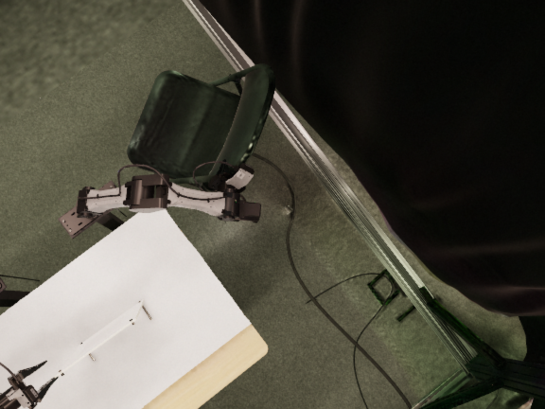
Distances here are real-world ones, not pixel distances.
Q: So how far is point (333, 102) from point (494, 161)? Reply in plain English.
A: Estimated: 2.4 ft.
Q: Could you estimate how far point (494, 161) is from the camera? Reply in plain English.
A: The camera is 4.7 ft from point (494, 161).
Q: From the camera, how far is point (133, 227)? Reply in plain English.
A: Its depth is about 5.6 ft.
